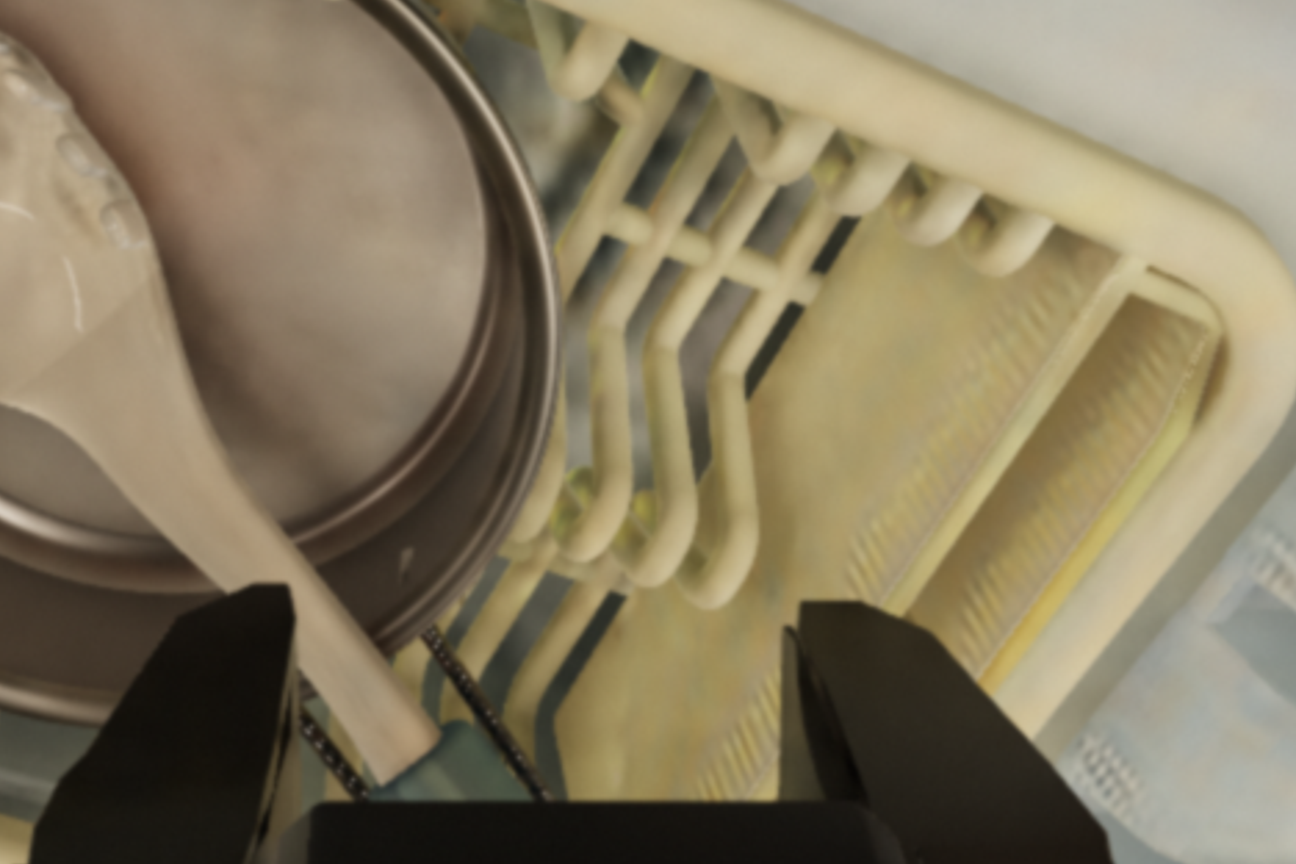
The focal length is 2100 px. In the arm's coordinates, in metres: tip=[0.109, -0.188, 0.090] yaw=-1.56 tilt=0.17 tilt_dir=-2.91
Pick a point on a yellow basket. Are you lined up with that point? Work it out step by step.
Yellow basket: at (967, 366)
Going straight down, the gripper lands at: (474, 185)
Error right in the picture ≈ 0.051 m
Error up in the picture ≈ -0.008 m
Picture right, in the arm's axes = (cos(yaw), sin(yaw)) = (cos(-1.56), sin(-1.56)) = (0.011, -1.000)
Picture up, in the arm's axes = (-sin(yaw), cos(yaw)) = (1.000, 0.011)
Move = error right × picture right + error up × picture up = 0.051 × (0.011, -1.000) + (-0.008) × (1.000, 0.011) = (-0.007, -0.051) m
Goal = tip + move = (0.109, -0.188) + (-0.007, -0.051) = (0.102, -0.239) m
Length of the move = √((-0.007)² + (-0.051)²) = 0.051 m
Lined up (within 0.02 m)? 0.051 ≥ 0.02, so no
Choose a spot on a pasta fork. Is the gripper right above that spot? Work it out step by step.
Pasta fork: at (51, 325)
Going straight down, the gripper lands at: (474, 185)
Error right in the picture ≈ -0.048 m
Error up in the picture ≈ -0.011 m
Picture right, in the arm's axes = (cos(yaw), sin(yaw)) = (cos(-1.56), sin(-1.56)) = (0.011, -1.000)
Picture up, in the arm's axes = (-sin(yaw), cos(yaw)) = (1.000, 0.011)
Move = error right × picture right + error up × picture up = -0.048 × (0.011, -1.000) + (-0.011) × (1.000, 0.011) = (-0.012, 0.048) m
Goal = tip + move = (0.109, -0.188) + (-0.012, 0.048) = (0.097, -0.140) m
Length of the move = √((-0.012)² + 0.048²) = 0.049 m
Lined up (within 0.02 m)? 0.049 ≥ 0.02, so no
